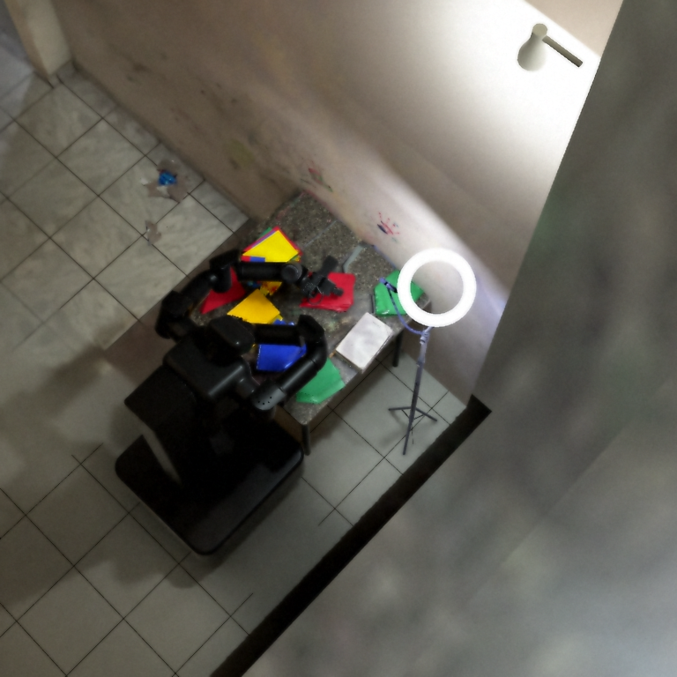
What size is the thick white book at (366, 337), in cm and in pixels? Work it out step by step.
Actual size ≈ 21.4 cm
Opposite edges: (346, 363), (380, 320)
Apparent size = √((380 − 346)² + (363 − 320)²) = 55 px
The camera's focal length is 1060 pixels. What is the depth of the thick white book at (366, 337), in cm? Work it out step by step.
Depth = focal length × actual size ÷ apparent size = 1060 × 21.4 ÷ 55 = 412.4 cm
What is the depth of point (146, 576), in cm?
454.8
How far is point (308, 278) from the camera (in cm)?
392.1
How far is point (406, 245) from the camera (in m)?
4.016
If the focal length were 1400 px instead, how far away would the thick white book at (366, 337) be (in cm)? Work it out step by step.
Depth = focal length × actual size ÷ apparent size = 1400 × 21.4 ÷ 55 = 544.7 cm
